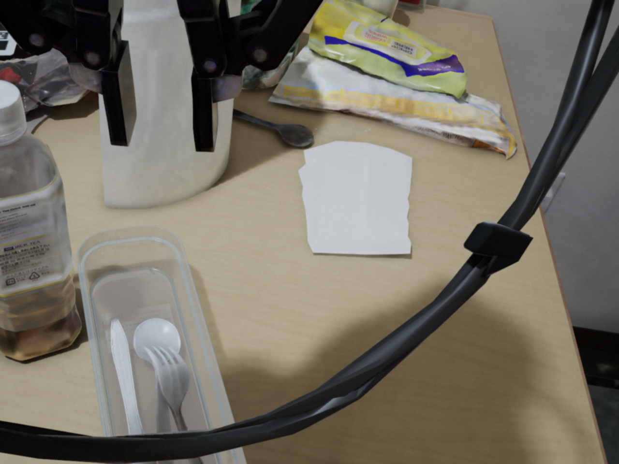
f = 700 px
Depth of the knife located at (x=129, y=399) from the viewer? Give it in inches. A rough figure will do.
20 inches

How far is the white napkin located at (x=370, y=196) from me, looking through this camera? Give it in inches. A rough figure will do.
28 inches

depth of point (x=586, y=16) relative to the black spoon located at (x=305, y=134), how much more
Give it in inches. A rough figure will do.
12 inches

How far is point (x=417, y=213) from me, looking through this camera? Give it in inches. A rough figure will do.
28 inches

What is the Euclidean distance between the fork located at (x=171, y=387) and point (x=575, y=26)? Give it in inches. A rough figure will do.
35 inches

